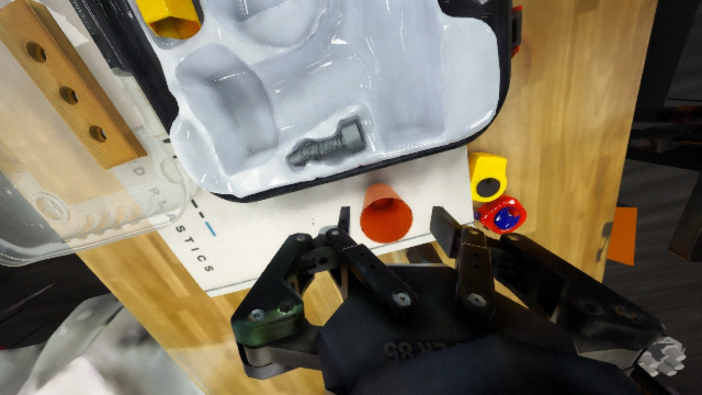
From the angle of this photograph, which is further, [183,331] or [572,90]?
[183,331]

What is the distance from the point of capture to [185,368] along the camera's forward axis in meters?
0.50

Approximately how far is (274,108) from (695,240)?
0.54 metres

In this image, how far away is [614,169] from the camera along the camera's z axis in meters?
0.31

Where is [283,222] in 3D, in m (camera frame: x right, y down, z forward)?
(-0.071, 0.026, 0.221)

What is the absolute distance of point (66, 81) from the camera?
0.16m

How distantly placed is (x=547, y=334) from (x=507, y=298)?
1.4cm

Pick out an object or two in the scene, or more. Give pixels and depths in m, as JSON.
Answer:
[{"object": "grey toy bolt", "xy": [347, 134], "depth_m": 0.133}, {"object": "brown wooden block", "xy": [49, 74], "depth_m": 0.157}, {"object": "orange cup", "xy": [392, 223], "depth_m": 0.189}]

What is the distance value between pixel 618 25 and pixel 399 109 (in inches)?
12.76

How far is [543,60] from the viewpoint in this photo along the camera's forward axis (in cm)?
26.0

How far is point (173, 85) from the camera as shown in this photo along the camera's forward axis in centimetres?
12.7

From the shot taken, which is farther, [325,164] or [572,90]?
[572,90]

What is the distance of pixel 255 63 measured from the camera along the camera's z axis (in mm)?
124

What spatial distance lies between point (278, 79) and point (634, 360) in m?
0.21

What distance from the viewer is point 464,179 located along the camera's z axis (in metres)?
0.20

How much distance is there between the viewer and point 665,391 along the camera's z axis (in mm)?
375

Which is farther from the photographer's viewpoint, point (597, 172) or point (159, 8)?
point (597, 172)

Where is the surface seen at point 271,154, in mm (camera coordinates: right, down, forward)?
(-59, -32, 156)
